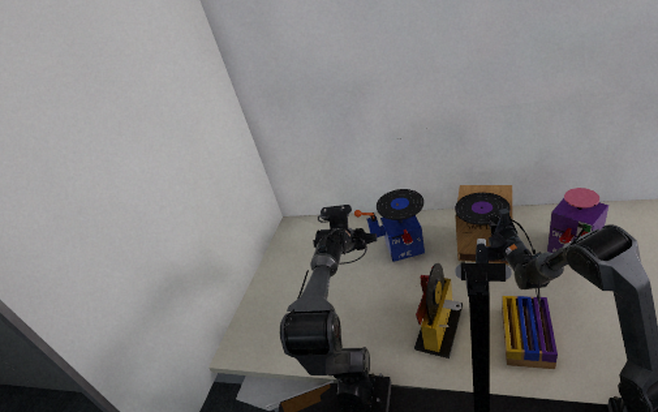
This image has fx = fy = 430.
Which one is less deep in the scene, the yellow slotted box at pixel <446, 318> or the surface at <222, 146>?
the yellow slotted box at pixel <446, 318>
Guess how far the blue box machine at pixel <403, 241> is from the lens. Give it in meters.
1.366m
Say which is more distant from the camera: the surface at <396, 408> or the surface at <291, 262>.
the surface at <291, 262>
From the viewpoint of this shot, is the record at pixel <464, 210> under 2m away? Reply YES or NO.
YES
